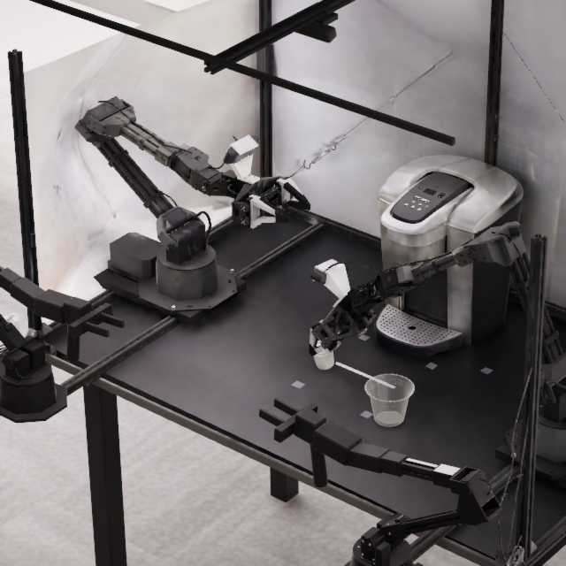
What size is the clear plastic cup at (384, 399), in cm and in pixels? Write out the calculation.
Physical span ≈ 10.1 cm
Edges: (377, 422), (394, 374)
Span in pixels = √((394 − 377)² + (422 − 374)²) = 51 px
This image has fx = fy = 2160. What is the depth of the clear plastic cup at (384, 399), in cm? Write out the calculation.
Distance from the camera = focal length × physical span ÷ span in pixels = 2160 × 10.1 ÷ 51 = 427.8 cm
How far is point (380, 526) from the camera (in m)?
3.659
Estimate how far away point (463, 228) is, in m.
4.237
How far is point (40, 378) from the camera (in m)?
4.125
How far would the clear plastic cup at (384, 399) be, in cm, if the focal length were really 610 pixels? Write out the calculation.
Distance from the camera = focal length × physical span ÷ span in pixels = 610 × 10.1 ÷ 51 = 120.8 cm
